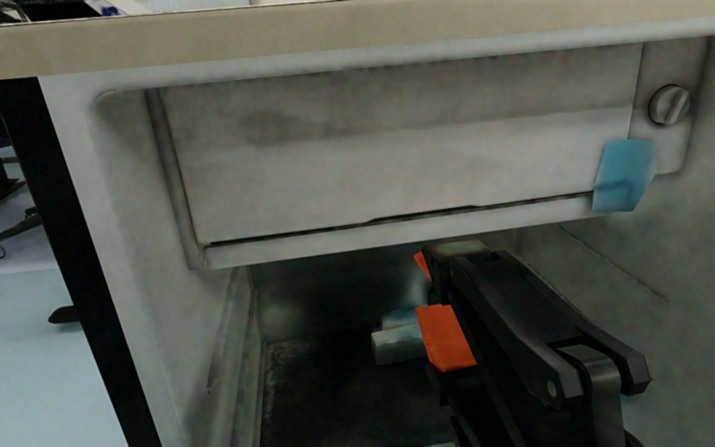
Estimate depth: the spot at (374,363).
Answer:
60.6 cm
What's the straight distance from the spot at (25,24) over to the spot at (374,363)?
Answer:
52.6 cm
Which is closer to where the photo was taken from, the spot at (314,71) or the spot at (501,221)?
Answer:
the spot at (314,71)
